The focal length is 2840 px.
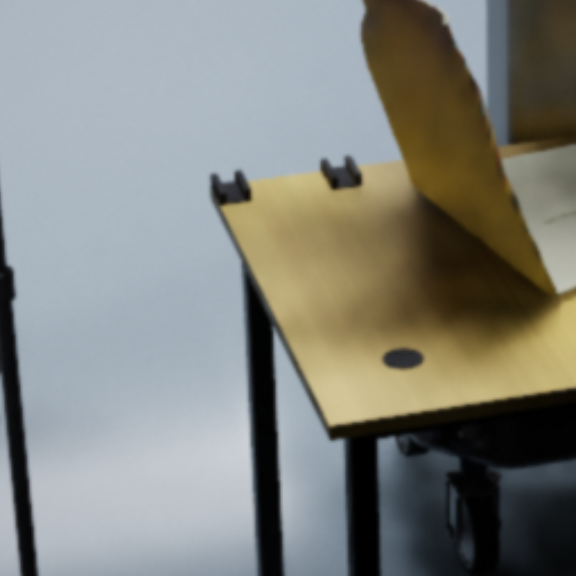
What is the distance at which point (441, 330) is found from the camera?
4.170 metres

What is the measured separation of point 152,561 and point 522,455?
717 mm

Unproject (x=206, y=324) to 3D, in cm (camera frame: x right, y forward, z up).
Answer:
(-16.6, 579.0, -7.4)

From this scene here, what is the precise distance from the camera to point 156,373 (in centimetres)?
561.8

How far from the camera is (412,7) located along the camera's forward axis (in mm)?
4146

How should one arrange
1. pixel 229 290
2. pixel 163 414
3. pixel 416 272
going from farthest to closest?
pixel 229 290
pixel 163 414
pixel 416 272

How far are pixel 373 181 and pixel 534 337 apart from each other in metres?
0.579

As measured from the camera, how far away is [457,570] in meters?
4.968

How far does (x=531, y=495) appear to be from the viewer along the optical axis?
5.172 m

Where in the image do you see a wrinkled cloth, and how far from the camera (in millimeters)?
(547, 195), 4536 millimeters

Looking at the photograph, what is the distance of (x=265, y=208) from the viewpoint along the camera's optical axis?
14.908 ft

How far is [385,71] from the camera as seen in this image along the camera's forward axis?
4378 mm

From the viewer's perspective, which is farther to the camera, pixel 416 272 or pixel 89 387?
pixel 89 387

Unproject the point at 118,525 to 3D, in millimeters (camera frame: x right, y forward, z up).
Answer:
(-306, 5139, -429)

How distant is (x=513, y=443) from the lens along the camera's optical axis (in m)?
4.801

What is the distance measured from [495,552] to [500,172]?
960 mm

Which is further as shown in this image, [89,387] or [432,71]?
[89,387]

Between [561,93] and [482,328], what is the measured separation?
27.67 inches
